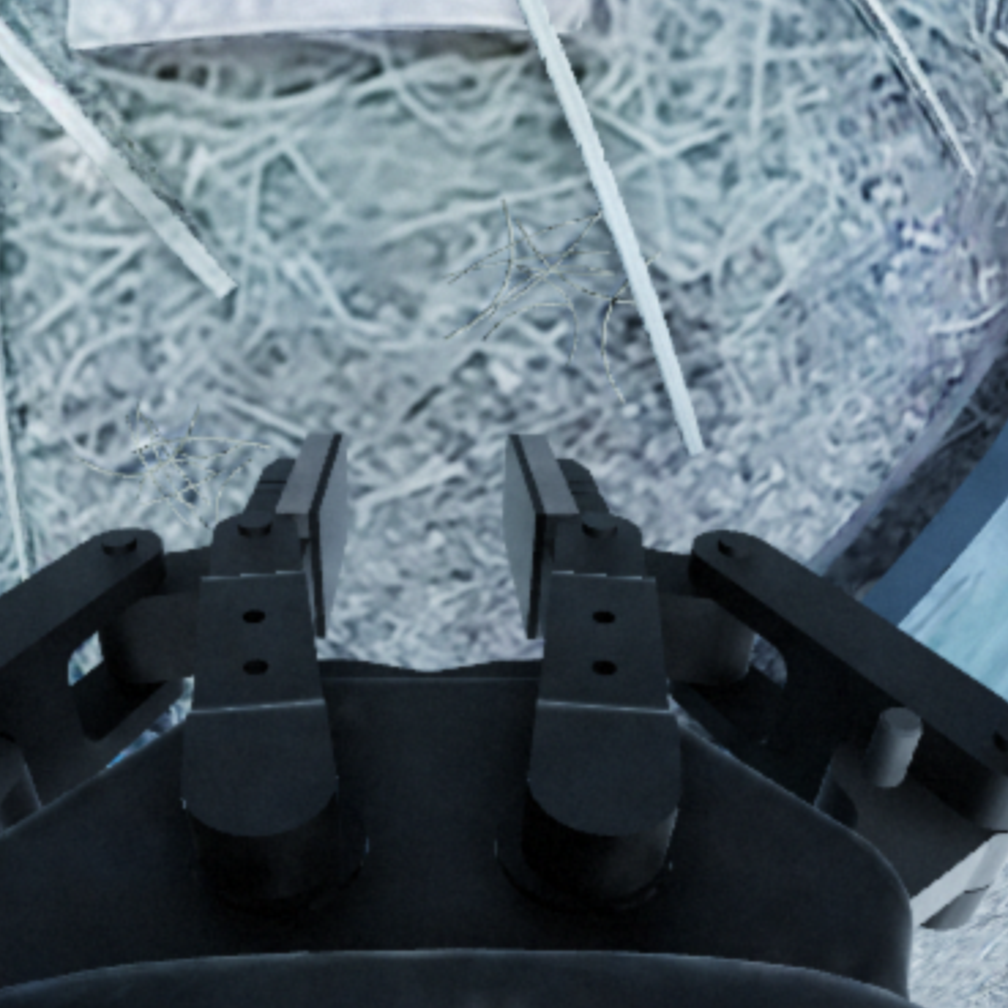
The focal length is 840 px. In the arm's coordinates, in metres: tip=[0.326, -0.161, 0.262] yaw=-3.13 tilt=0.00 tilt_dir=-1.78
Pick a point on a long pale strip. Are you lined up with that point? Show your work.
Long pale strip: pixel (36, 83)
Going straight down, the gripper lands at: (424, 298)
Error right in the picture ≈ -0.138 m
Error up in the picture ≈ 0.090 m
Picture right, in the arm's axes = (cos(yaw), sin(yaw)) = (cos(-3.13), sin(-3.13)) = (-1.000, -0.012)
Picture up, in the arm's axes = (-sin(yaw), cos(yaw)) = (0.012, -1.000)
Move = error right × picture right + error up × picture up = -0.138 × (-1.000, -0.012) + 0.090 × (0.012, -1.000) = (0.139, -0.088) m
New position = tip + move = (0.326, -0.161) + (0.139, -0.088) = (0.465, -0.249) m
Distance to move = √(0.139² + (-0.088)²) = 0.165 m
Lined up (within 0.02 m)? 0.165 ≥ 0.02, so no
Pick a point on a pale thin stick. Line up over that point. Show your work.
Pale thin stick: pixel (635, 260)
Going straight down, the gripper lands at: (424, 298)
Error right in the picture ≈ 0.076 m
Error up in the picture ≈ 0.020 m
Picture right, in the arm's axes = (cos(yaw), sin(yaw)) = (cos(-3.13), sin(-3.13)) = (-1.000, -0.012)
Picture up, in the arm's axes = (-sin(yaw), cos(yaw)) = (0.012, -1.000)
Move = error right × picture right + error up × picture up = 0.076 × (-1.000, -0.012) + 0.020 × (0.012, -1.000) = (-0.076, -0.021) m
New position = tip + move = (0.326, -0.161) + (-0.076, -0.021) = (0.250, -0.182) m
Distance to move = √((-0.076)² + (-0.021)²) = 0.079 m
Lined up already (within 0.02 m)? 0.079 ≥ 0.02, so no
